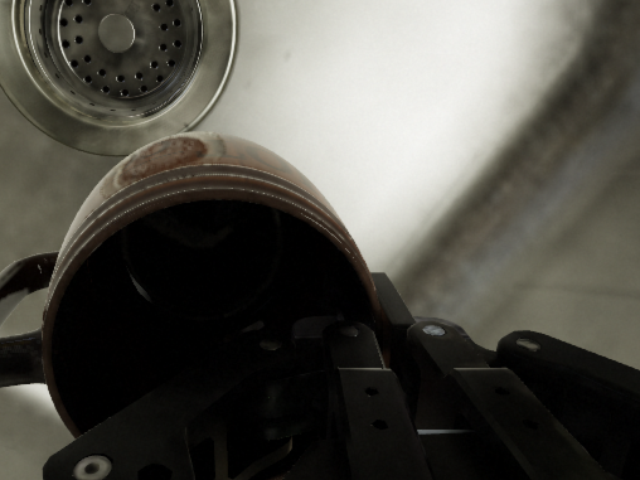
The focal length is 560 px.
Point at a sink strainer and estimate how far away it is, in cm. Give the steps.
Location: (95, 3)
Endpoints: (25, 25), (204, 25)
Size in the image = 204 - 25 = 179 px
Actual size ≈ 8.3 cm
Depth = focal length · actual size / size in the image = 560 · 8.3 / 179 = 26.0 cm
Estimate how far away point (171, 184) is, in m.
0.130
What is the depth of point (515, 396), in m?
0.095
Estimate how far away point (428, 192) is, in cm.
29.9
